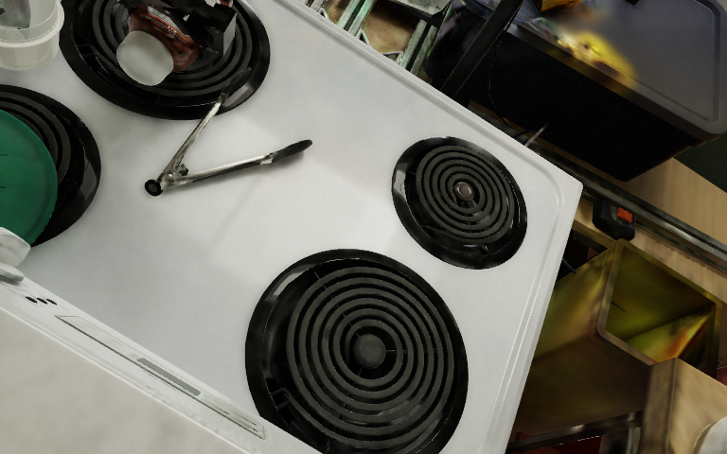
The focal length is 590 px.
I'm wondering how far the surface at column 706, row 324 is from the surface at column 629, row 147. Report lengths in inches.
12.9
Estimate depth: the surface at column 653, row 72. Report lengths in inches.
38.1
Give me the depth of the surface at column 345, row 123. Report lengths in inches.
29.9
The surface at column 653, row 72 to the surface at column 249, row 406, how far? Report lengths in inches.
32.6
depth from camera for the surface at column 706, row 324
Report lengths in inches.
39.4
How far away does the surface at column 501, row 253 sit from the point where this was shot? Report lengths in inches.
29.1
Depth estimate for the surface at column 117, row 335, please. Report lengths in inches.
16.4
